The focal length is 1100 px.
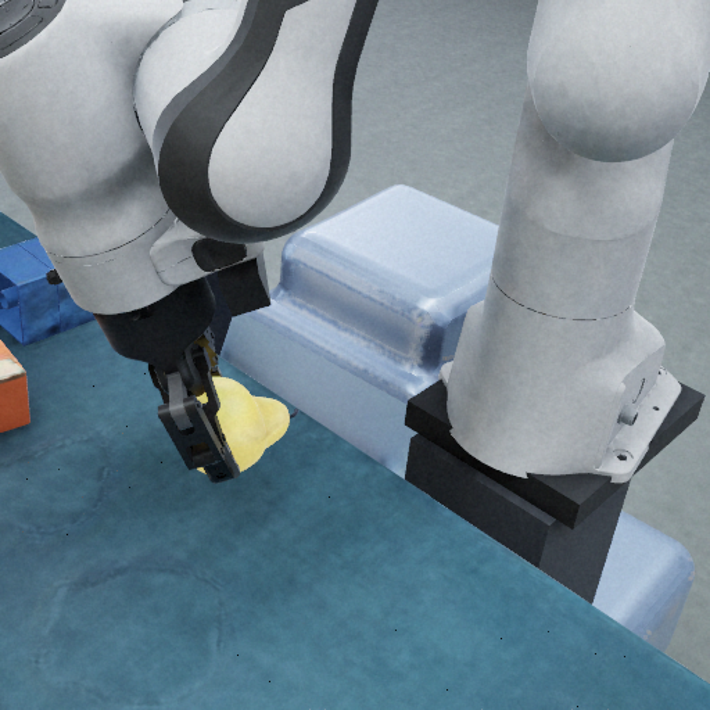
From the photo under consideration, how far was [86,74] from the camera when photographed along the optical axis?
0.580 m

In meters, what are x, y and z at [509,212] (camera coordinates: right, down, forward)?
(0.110, -0.101, 0.783)

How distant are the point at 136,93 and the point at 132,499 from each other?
1.112 ft

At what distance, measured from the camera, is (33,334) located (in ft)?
3.188

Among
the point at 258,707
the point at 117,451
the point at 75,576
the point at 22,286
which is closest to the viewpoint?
the point at 258,707

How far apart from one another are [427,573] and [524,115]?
1.102ft

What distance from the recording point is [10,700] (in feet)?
2.217

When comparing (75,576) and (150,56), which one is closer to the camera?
(150,56)

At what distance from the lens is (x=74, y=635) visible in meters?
0.720

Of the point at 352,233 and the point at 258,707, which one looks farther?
the point at 352,233

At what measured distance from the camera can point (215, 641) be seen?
0.726 metres

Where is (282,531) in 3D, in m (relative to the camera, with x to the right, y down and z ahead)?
(-0.054, 0.131, 0.813)

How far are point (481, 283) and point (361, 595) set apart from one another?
0.408 m

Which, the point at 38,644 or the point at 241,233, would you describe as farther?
the point at 38,644

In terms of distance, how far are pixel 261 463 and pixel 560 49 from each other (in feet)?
1.337

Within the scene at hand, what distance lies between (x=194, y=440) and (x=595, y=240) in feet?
0.989

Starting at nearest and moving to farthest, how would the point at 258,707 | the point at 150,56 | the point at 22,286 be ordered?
the point at 150,56
the point at 258,707
the point at 22,286

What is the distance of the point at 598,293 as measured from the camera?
77.7 centimetres

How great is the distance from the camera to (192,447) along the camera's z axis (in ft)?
2.431

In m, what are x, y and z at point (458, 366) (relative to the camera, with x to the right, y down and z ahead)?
(0.085, 0.010, 0.903)

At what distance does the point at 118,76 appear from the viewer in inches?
23.64

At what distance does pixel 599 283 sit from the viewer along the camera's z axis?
77.2cm

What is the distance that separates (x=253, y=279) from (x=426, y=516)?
27.1 cm
